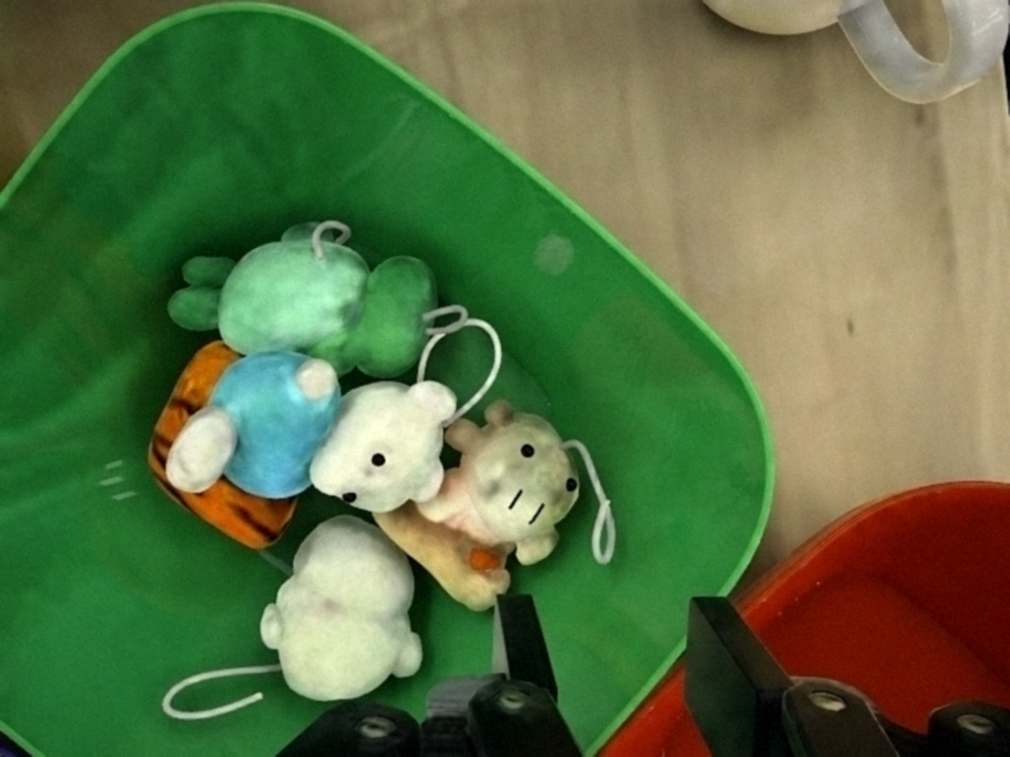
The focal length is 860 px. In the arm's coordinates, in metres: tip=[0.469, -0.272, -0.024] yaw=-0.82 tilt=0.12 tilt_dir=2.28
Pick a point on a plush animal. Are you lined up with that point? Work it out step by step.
Plush animal: pixel (513, 479)
Going straight down, the gripper lands at: (594, 538)
Gap right in the picture ~ -0.022 m
Gap up in the picture ~ 0.011 m
Picture right, in the arm's axes = (cos(yaw), sin(yaw)) = (cos(-0.82), sin(-0.82)) = (0.682, -0.731)
Picture up, in the arm's axes = (-sin(yaw), cos(yaw)) = (0.731, 0.682)
Move = gap right * picture right + gap up * picture up = -0.022 * (0.682, -0.731) + 0.011 * (0.731, 0.682) = (-0.007, 0.024) m
Goal = tip + move = (0.469, -0.272) + (-0.007, 0.024) = (0.462, -0.248) m
Length of the move = sqrt((-0.007)**2 + 0.024**2) = 0.025 m
Lined up (within 0.02 m)? 0.025 >= 0.02, so no
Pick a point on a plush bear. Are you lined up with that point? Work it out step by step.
Plush bear: pixel (317, 431)
Going straight down, the gripper lands at: (594, 538)
Gap right in the picture ~ -0.074 m
Gap up in the picture ~ 0.026 m
Picture right, in the arm's axes = (cos(yaw), sin(yaw)) = (cos(-0.82), sin(-0.82)) = (0.682, -0.731)
Picture up, in the arm's axes = (-sin(yaw), cos(yaw)) = (0.731, 0.682)
Move = gap right * picture right + gap up * picture up = -0.074 * (0.682, -0.731) + 0.026 * (0.731, 0.682) = (-0.031, 0.072) m
Goal = tip + move = (0.469, -0.272) + (-0.031, 0.072) = (0.438, -0.200) m
Length of the move = sqrt((-0.031)**2 + 0.072**2) = 0.078 m
Lined up (within 0.02 m)? 0.078 >= 0.02, so no
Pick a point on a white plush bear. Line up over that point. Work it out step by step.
White plush bear: pixel (329, 622)
Going straight down, the gripper lands at: (594, 538)
Gap right in the picture ~ -0.076 m
Gap up in the picture ~ -0.036 m
Picture right, in the arm's axes = (cos(yaw), sin(yaw)) = (cos(-0.82), sin(-0.82)) = (0.682, -0.731)
Picture up, in the arm's axes = (-sin(yaw), cos(yaw)) = (0.731, 0.682)
Move = gap right * picture right + gap up * picture up = -0.076 * (0.682, -0.731) + (-0.036) * (0.731, 0.682) = (-0.078, 0.031) m
Goal = tip + move = (0.469, -0.272) + (-0.078, 0.031) = (0.391, -0.241) m
Length of the move = sqrt((-0.078)**2 + 0.031**2) = 0.084 m
Already lined up (within 0.02 m)? 0.084 >= 0.02, so no
